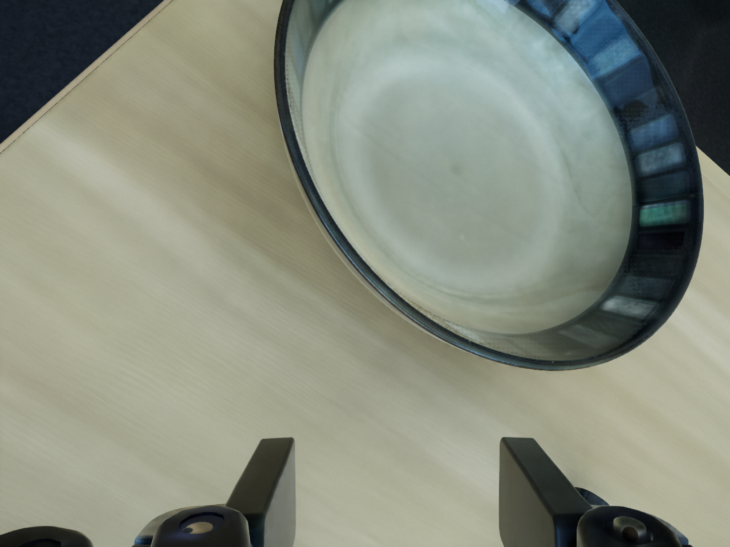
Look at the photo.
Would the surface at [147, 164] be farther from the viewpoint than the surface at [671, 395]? no
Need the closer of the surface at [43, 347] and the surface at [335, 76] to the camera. surface at [43, 347]
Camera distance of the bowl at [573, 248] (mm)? 276
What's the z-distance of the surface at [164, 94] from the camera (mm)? 237
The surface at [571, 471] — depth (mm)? 265
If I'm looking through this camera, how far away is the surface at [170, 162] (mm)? 230
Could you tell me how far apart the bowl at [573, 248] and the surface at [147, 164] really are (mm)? 194
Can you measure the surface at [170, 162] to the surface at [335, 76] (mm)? 78
